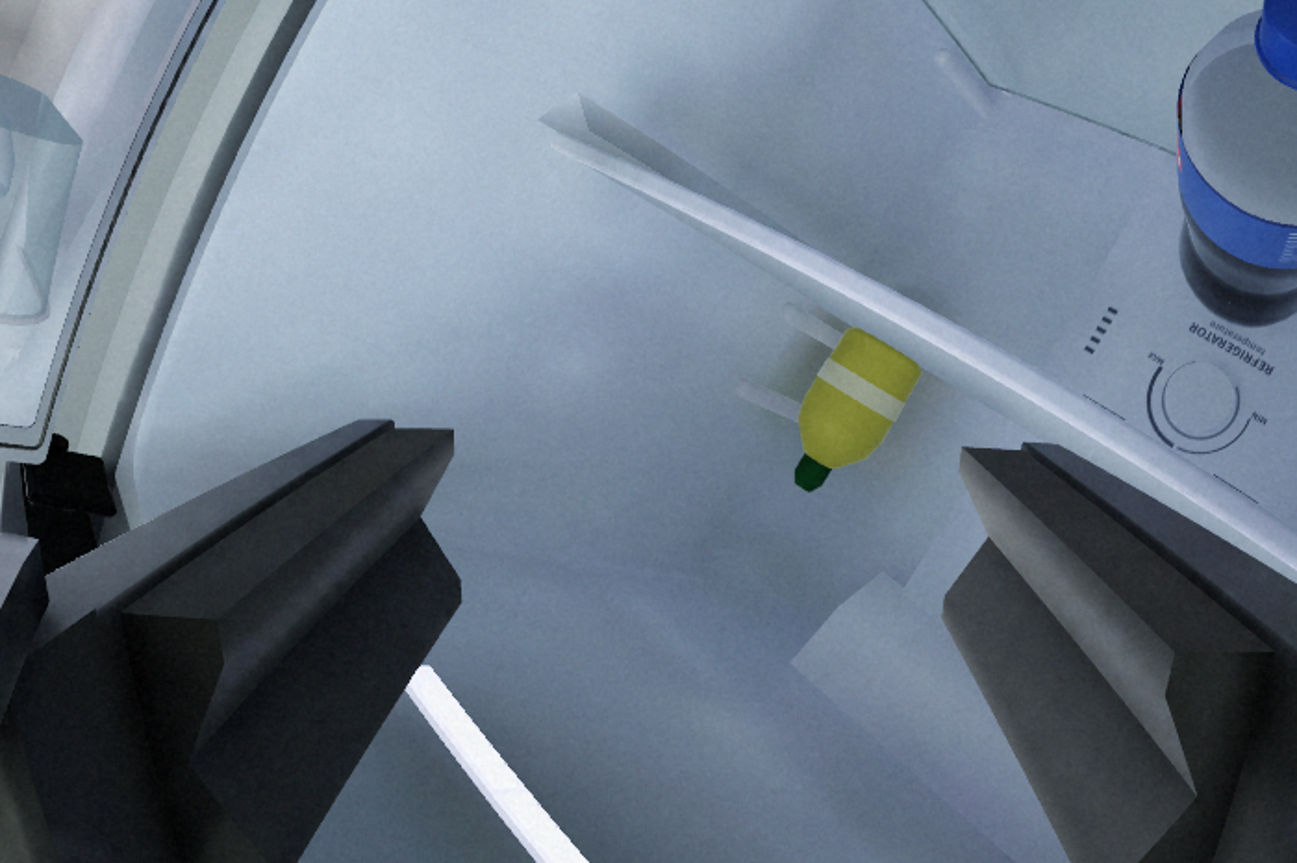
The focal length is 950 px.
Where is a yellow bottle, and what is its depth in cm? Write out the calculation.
Location: (856, 423)
Opposite edges: (815, 381), (891, 425)
Span in the image = √((891 - 815)² + (425 - 381)²) = 88 px
True span ≈ 5.3 cm
Depth = focal length × true span / span in the image = 950 × 5.3 / 88 = 57.2 cm
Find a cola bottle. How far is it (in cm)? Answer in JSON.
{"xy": [1238, 149], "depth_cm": 27.2}
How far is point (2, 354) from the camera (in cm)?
26.8
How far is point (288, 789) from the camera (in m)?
0.06
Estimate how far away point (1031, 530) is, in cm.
8.0
